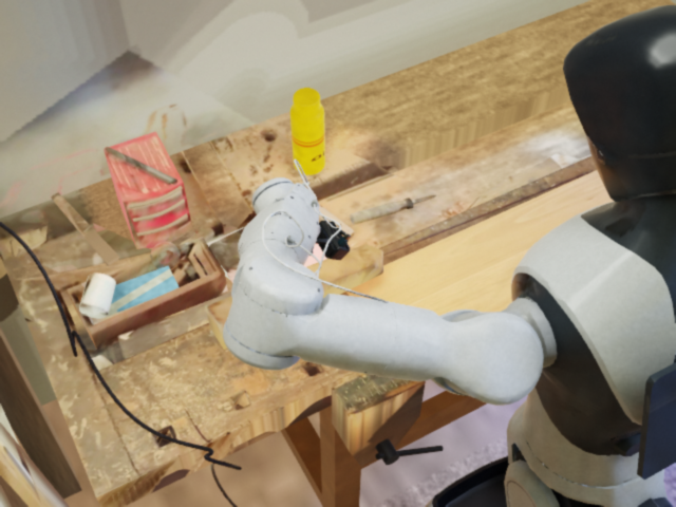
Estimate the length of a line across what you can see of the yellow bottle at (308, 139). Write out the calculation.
Actual size ≈ 6.9 cm
Opposite edges: (291, 140), (325, 139)
Size in pixels = √((325 − 291)² + (140 − 139)²) = 34 px
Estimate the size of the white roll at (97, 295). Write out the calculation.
Actual size ≈ 8.5 cm
Opposite edges: (92, 317), (103, 273)
Size in pixels = √((103 − 92)² + (317 − 273)²) = 45 px
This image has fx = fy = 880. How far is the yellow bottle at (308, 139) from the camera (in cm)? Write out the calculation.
Depth = focal length × actual size ÷ size in pixels = 880 × 6.9 ÷ 34 = 178.6 cm
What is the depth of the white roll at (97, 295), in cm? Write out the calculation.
Depth = focal length × actual size ÷ size in pixels = 880 × 8.5 ÷ 45 = 166.2 cm
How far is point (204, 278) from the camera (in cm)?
168.4
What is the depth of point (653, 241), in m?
1.056
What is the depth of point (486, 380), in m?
1.073
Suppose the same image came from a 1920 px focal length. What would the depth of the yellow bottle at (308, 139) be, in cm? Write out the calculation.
Depth = focal length × actual size ÷ size in pixels = 1920 × 6.9 ÷ 34 = 389.6 cm
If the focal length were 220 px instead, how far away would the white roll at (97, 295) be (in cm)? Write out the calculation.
Depth = focal length × actual size ÷ size in pixels = 220 × 8.5 ÷ 45 = 41.6 cm
